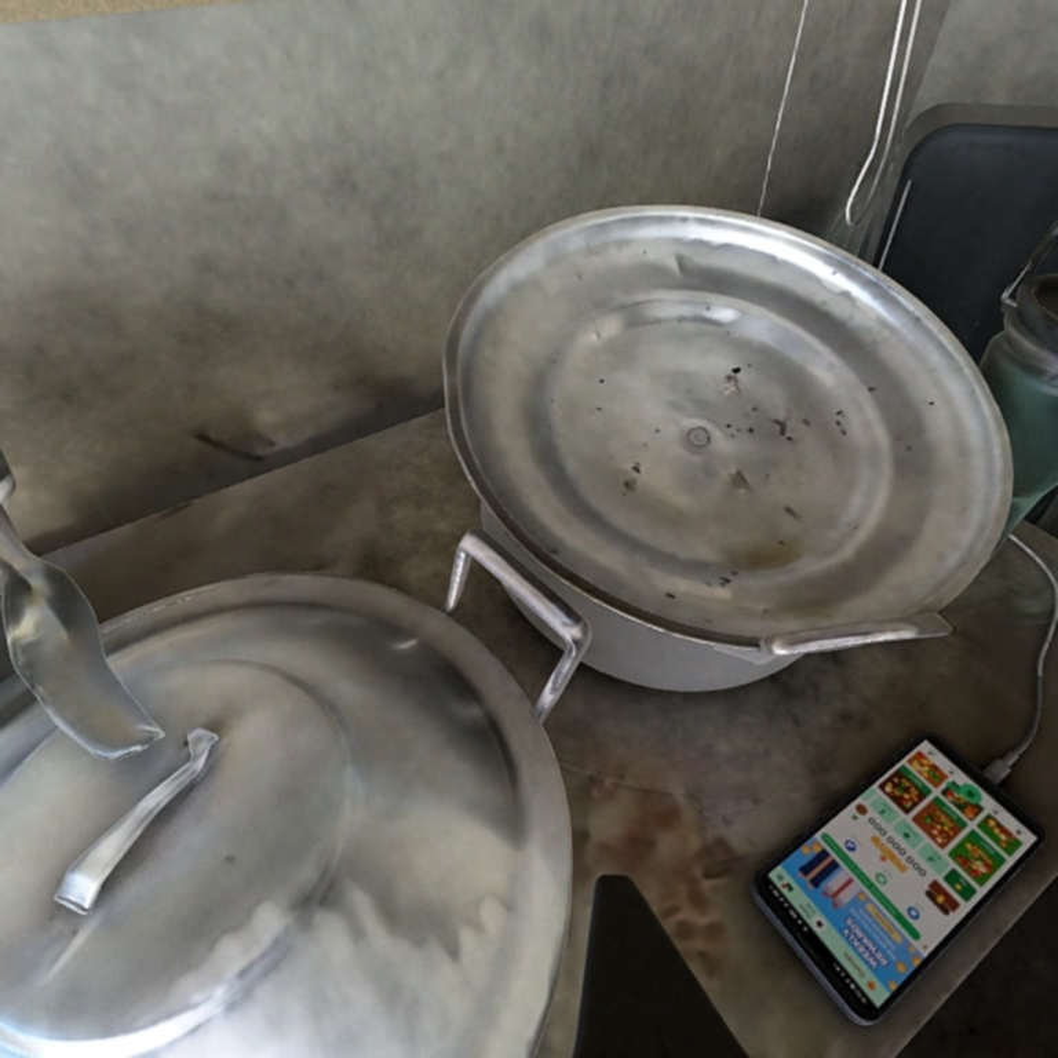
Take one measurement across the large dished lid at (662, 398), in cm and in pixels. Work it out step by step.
Actual size ≈ 33.1 cm
Edges: (462, 298), (987, 560)
Size in pixels = sqrt((987 - 462)^2 + (560 - 298)^2) = 587 px
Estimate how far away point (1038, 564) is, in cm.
52.7
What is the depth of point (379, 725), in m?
0.244
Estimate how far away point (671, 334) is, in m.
0.467
